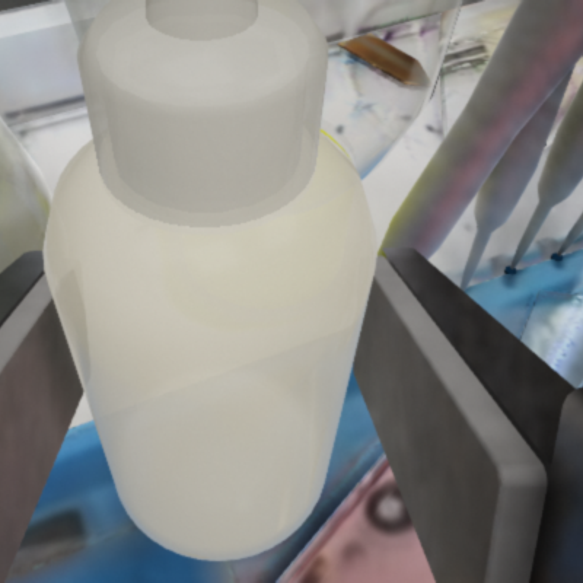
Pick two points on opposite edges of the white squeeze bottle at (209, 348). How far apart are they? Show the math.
Physical span ≈ 3.0 cm
Edge pixels: (71, 352), (357, 344)
Apparent span = √((357 − 71)² + (352 − 344)²) = 286 px
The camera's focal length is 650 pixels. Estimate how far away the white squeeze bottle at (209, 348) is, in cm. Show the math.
Depth = focal length × physical span ÷ apparent span = 650 × 3.0 ÷ 286 = 6.8 cm
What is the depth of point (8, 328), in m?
0.064
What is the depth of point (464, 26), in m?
0.241
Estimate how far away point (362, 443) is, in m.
0.133
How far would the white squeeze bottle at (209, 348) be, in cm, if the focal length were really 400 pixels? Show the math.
Depth = focal length × physical span ÷ apparent span = 400 × 3.0 ÷ 286 = 4.2 cm
